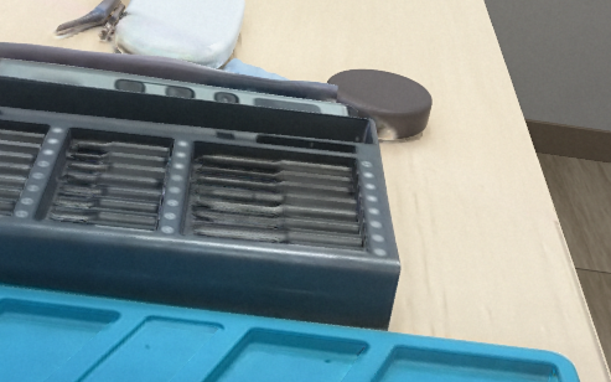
Guess how far pixel (x=298, y=346) is from the lens. (in inches)
Answer:
Approximately 9.8 inches.
Is it the case that pixel (x=88, y=65) is closer to the camera than pixel (x=232, y=191)? True or false?
Answer:
False.
Tell me how far into the scene pixel (x=284, y=94) sits, measured from the camera. (in inches)
Answer:
Approximately 14.1 inches.
How far are pixel (x=148, y=148) and pixel (x=36, y=280) from each other, in inches?
Answer:
Approximately 2.3 inches.
Does the gap between the lens and pixel (x=148, y=148) exceed 20 inches? True or false?
Answer:
False.
depth from camera for pixel (x=316, y=304)
(in inches)
Answer:
Approximately 10.1 inches.
Please tell me the depth of pixel (x=36, y=280) as seen from the camera. (in inches)
Answer:
Approximately 9.9 inches.
